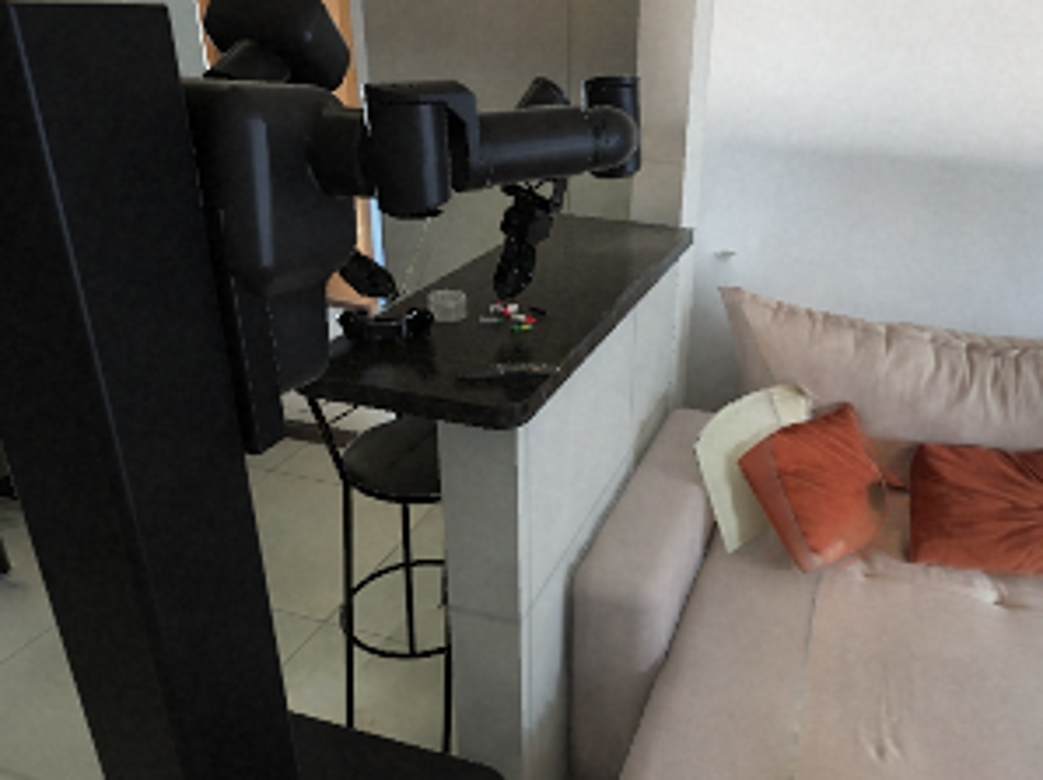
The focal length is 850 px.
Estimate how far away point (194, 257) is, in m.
0.874
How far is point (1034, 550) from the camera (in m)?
2.104
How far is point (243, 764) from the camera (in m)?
1.090
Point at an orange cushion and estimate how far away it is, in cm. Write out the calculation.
Pixel: (999, 529)
Edges: (987, 451), (987, 573)
Span in the image = 573 − 451 = 122 px
Physical span ≈ 31.8 cm
Depth = focal length × physical span / span in the image = 850 × 31.8 / 122 = 221.6 cm
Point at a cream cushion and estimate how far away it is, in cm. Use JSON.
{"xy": [715, 466], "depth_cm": 208.5}
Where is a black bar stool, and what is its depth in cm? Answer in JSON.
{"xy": [397, 456], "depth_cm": 172.7}
